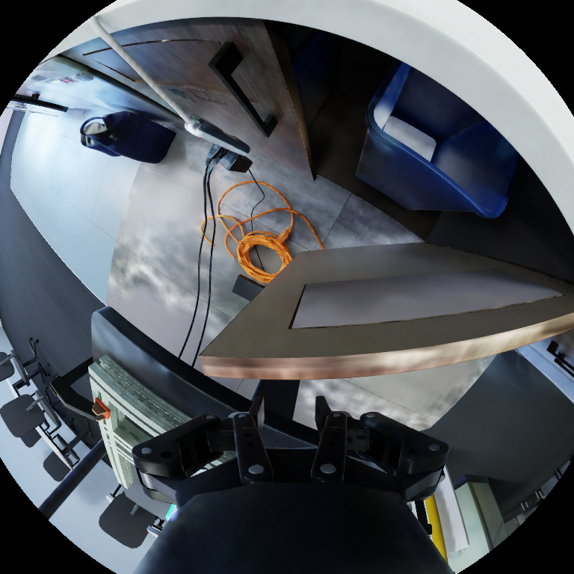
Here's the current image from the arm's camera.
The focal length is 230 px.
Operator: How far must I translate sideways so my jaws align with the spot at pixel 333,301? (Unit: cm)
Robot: right by 4.9cm
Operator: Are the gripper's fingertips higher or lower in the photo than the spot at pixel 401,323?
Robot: lower
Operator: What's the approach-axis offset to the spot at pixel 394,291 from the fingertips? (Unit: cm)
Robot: 7.9cm
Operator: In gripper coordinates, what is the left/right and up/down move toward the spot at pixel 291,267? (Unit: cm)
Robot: right by 0.7cm, then up by 17.8cm
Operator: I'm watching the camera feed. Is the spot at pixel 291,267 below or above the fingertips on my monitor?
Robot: above
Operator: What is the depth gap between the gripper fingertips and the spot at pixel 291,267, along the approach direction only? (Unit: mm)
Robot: 334mm
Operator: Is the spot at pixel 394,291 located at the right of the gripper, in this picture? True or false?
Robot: true
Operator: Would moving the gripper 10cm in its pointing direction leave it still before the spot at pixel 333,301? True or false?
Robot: false
